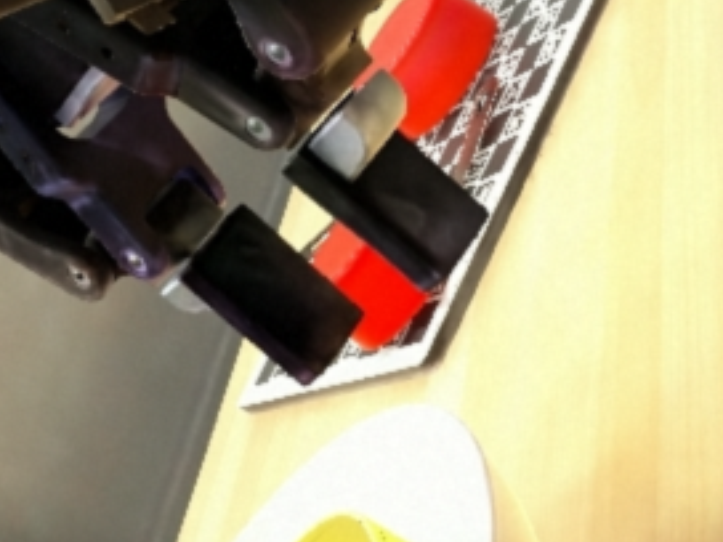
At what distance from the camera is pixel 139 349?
990mm

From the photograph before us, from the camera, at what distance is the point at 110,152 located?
0.31m

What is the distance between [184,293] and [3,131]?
5.1cm

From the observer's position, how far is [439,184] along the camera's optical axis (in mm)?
288

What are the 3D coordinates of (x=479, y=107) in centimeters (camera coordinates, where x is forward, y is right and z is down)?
(64.5, 5.1, -7.1)

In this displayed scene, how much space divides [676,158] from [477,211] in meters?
0.21

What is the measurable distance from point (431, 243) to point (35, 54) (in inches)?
3.28

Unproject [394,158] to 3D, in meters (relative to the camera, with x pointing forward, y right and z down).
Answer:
(0.286, 0.006, -0.022)

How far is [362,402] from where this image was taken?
609mm

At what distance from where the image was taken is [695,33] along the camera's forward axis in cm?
52.3

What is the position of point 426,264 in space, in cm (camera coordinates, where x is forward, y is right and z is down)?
(27.8, 1.2, -0.1)

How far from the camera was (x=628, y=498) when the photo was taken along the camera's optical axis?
1.293ft

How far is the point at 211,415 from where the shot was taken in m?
0.99

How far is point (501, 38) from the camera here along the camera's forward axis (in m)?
0.70

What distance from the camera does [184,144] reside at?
12.72 inches
